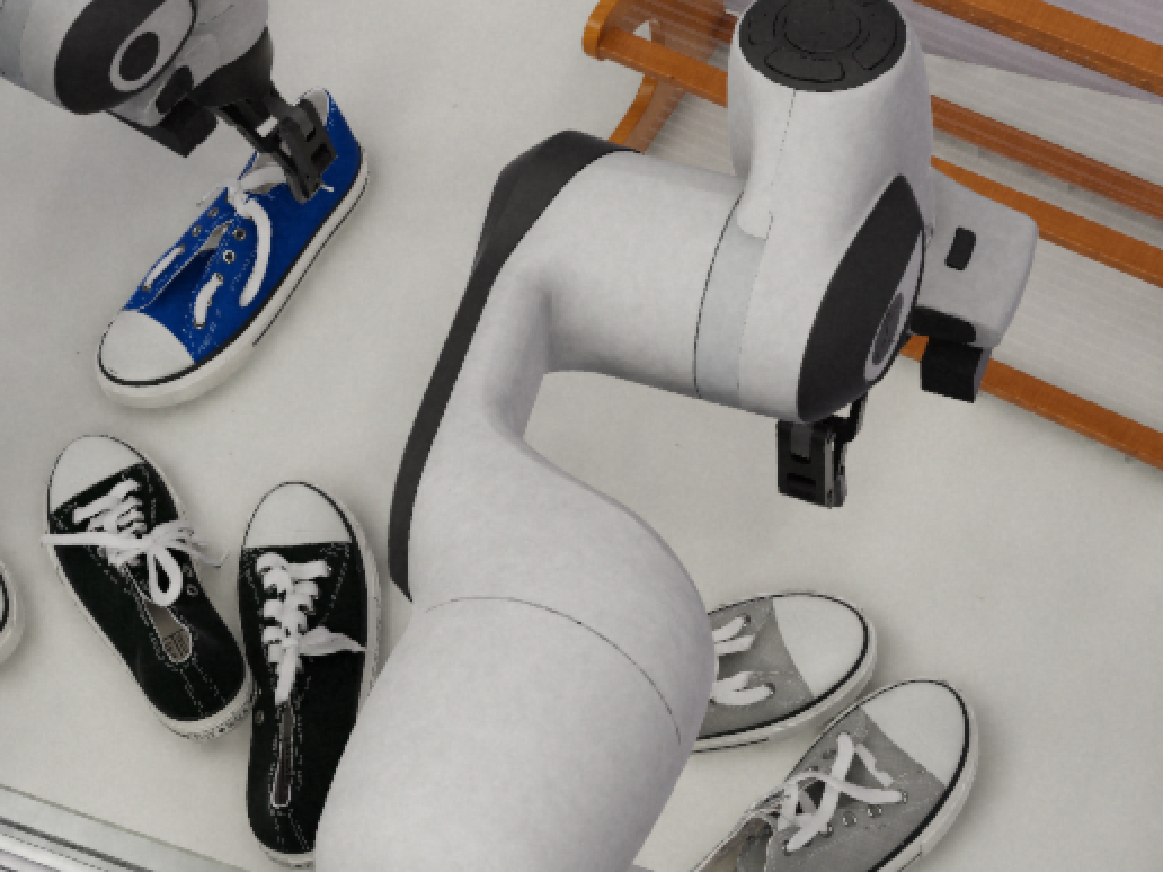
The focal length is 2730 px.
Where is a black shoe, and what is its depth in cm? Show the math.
Position in the image: (93, 517)
Edge pixels: (93, 628), (199, 552)
Apparent span = sqrt((199 - 93)**2 + (628 - 552)**2) = 130 px
True span ~ 8.7 cm
Distance = focal length * true span / apparent span = 2730 * 8.7 / 130 = 182.7 cm
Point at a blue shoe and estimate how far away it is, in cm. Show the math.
Position in the image: (253, 269)
Edge pixels: (191, 224), (292, 298)
Apparent span = sqrt((292 - 191)**2 + (298 - 224)**2) = 125 px
True span ~ 8.6 cm
Distance = focal length * true span / apparent span = 2730 * 8.6 / 125 = 187.8 cm
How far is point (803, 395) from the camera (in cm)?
111.7
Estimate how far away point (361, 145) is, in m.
1.945
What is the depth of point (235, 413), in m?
1.846
